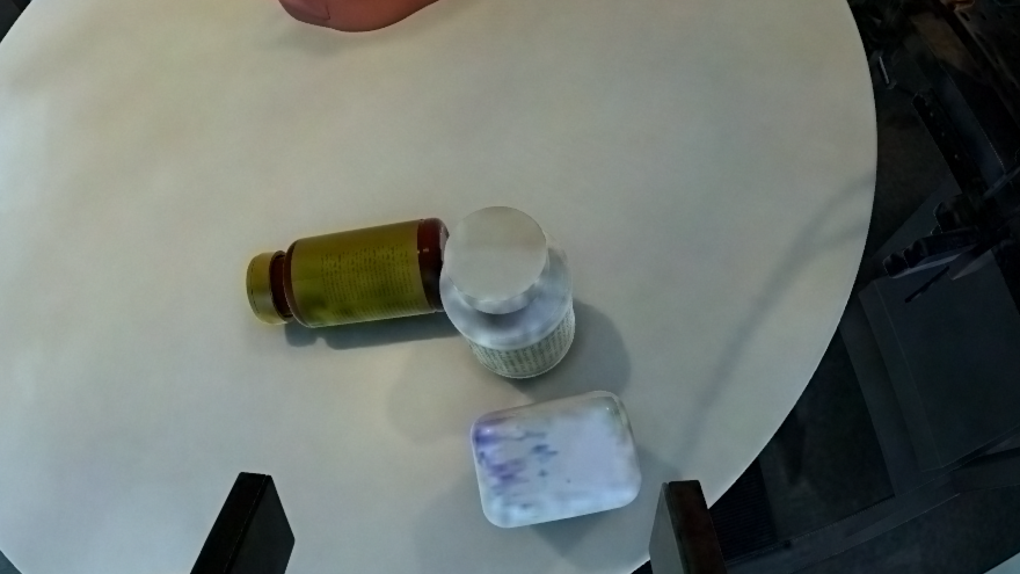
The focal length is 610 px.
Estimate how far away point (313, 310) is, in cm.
29.4
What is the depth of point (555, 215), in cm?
34.2
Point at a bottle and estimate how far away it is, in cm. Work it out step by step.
Location: (299, 287)
Opposite edges: (355, 229), (368, 321)
Size in the image = sqrt((368 - 355)**2 + (321 - 229)**2) = 93 px
True size ~ 4.7 cm
Distance = focal length * true size / size in the image = 610 * 4.7 / 93 = 30.8 cm
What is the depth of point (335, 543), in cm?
28.1
